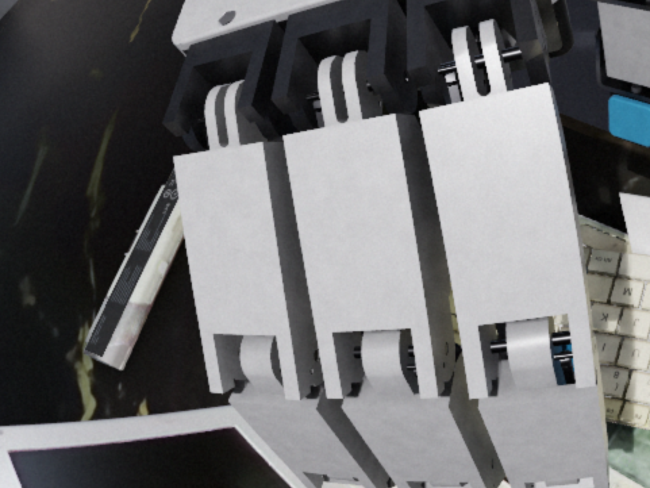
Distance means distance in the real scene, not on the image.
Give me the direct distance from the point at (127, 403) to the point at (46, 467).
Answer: Approx. 8.9 in
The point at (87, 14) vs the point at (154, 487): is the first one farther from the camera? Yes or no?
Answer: Yes
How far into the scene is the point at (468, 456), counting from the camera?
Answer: Approx. 5.9 in
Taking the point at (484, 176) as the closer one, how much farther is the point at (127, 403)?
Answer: Approx. 14.4 in
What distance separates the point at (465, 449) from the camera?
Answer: Approx. 5.9 in
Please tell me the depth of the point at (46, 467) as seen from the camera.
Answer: Approx. 10.2 in
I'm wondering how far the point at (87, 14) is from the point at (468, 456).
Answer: Approx. 44.3 in
